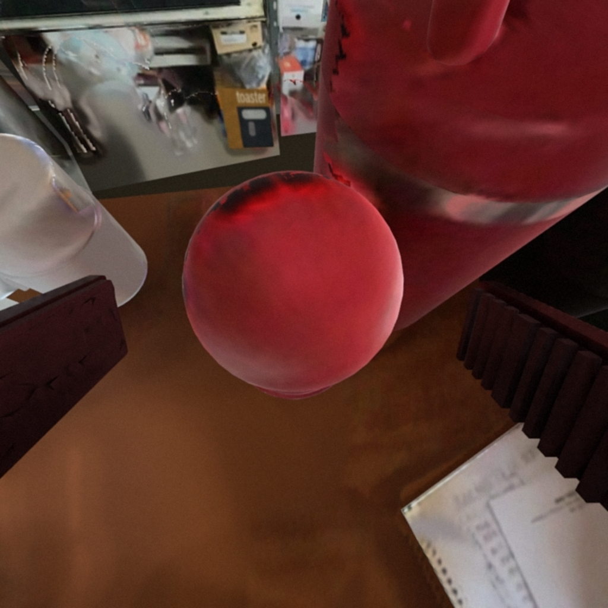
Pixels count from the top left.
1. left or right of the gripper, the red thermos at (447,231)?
Right
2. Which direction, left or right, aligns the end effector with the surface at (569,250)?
Right
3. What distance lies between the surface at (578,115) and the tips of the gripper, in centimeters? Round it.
8 cm
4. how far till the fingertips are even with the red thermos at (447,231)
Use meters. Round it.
0.04 m
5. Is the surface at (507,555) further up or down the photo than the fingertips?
Down
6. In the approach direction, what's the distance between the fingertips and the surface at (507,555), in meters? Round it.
0.06 m
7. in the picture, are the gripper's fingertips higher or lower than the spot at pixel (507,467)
Higher
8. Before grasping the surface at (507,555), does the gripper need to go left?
No
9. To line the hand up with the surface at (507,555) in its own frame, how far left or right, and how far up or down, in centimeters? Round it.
Right by 15 cm / down by 22 cm
